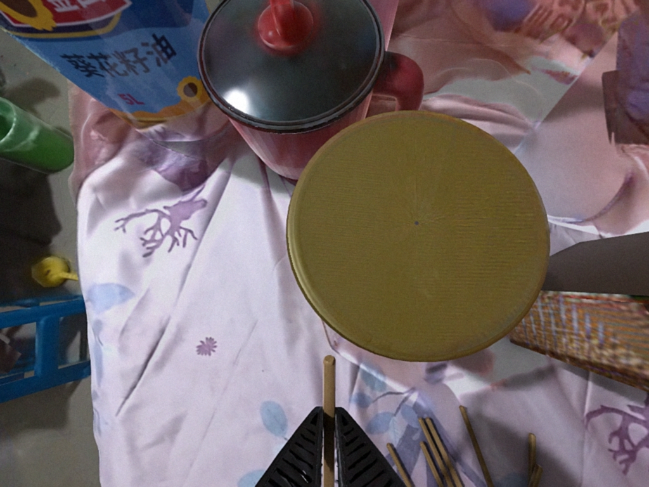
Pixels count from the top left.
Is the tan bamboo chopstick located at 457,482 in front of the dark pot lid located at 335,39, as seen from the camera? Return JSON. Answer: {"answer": false}
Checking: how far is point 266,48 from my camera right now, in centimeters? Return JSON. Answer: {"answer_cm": 16.9}
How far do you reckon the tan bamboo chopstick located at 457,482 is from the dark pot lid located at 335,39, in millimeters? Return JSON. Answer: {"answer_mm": 439}
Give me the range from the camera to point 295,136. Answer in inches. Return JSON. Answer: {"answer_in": 7.1}
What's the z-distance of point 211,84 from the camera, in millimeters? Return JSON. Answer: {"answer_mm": 179}
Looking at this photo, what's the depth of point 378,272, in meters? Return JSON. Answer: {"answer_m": 0.101}
